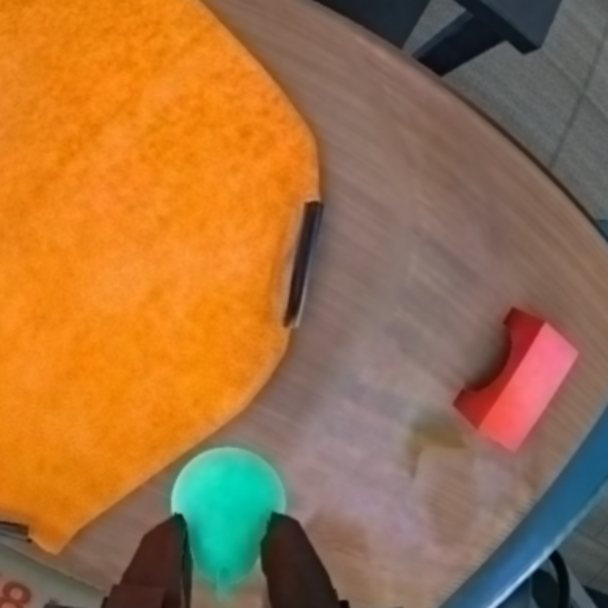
From the camera, how far is the spot at pixel (286,88), in m? Number only.
0.169
Of the red arch block at (544,369) and the green pear at (222,547), which one is farther from the camera?
red arch block
Compare the depth of the orange cloth at (69,189) and the spot at pixel (450,459). Which is farther?
spot at pixel (450,459)
Not the pixel distance, the real one: how far is the spot at pixel (450,459) from the red arch block at (544,369), in m? Number only.
0.073
For the spot at pixel (607,148) and the spot at pixel (18,330), which is farther from the camera?
spot at pixel (607,148)
How much distance lies between the orange cloth at (69,189) and the green pear at (222,547), point to point, in m? Number only.
0.151
Camera distance of the spot at pixel (3,264), in m? Number only.
0.163
Estimate the distance that separates the spot at pixel (3,264) and the spot at pixel (225,247). Answer in m. Number only.
0.101
